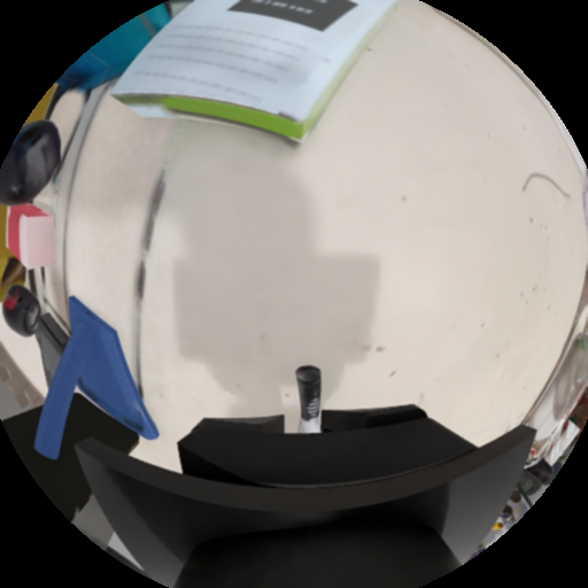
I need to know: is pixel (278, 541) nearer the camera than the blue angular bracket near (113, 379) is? Yes
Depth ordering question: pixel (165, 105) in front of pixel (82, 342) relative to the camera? Yes
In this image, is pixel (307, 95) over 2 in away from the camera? Yes
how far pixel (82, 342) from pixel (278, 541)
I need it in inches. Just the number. 6.4
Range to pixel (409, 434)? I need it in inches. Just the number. 1.6
